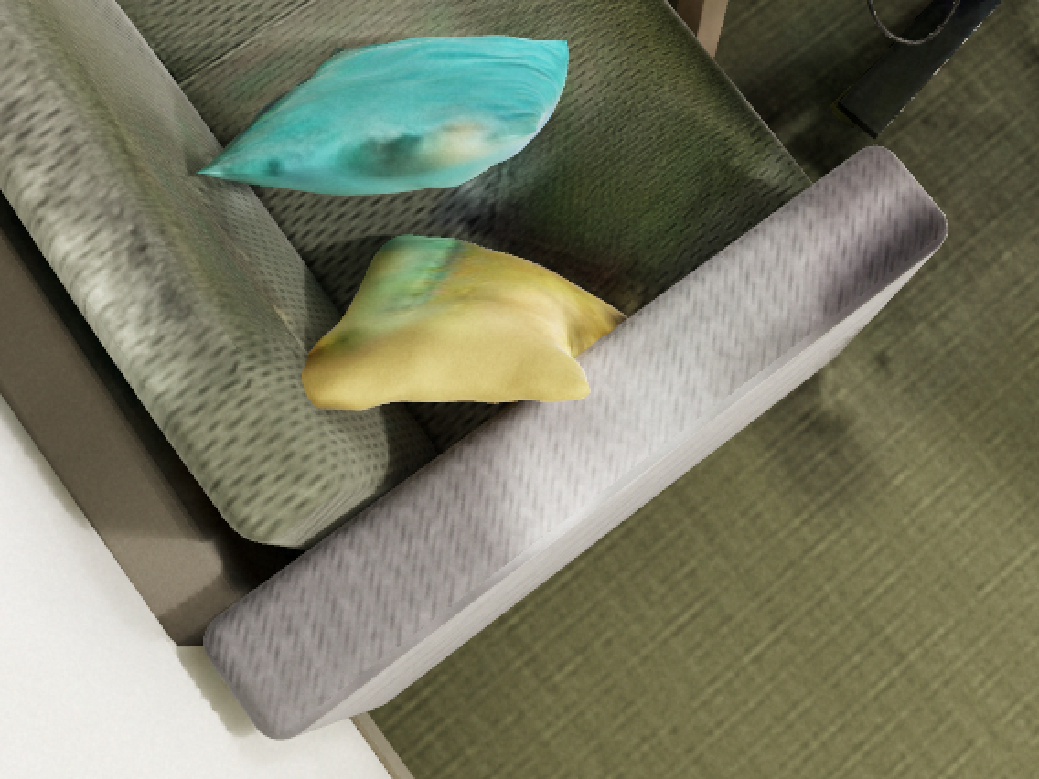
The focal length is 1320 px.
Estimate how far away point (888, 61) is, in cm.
189.8
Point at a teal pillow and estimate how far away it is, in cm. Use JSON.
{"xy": [370, 96], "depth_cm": 121.0}
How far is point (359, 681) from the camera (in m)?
1.11
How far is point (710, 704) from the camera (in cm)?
174.5
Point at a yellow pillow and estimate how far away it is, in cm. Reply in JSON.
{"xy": [460, 293], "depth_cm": 122.1}
